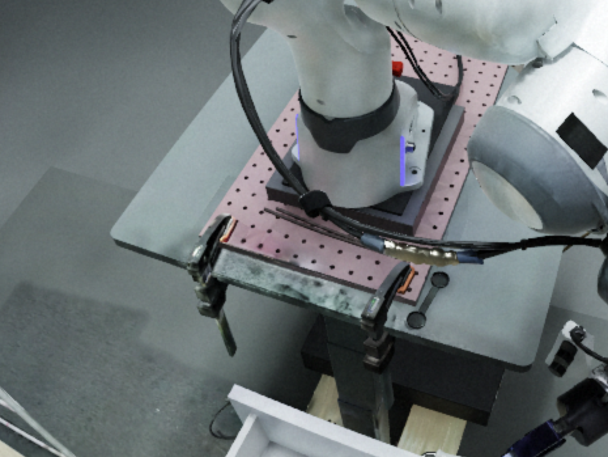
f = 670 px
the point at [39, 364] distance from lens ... 186.6 centimeters.
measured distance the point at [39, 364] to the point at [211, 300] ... 123.7 centimeters.
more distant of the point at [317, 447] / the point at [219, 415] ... The point at [219, 415].
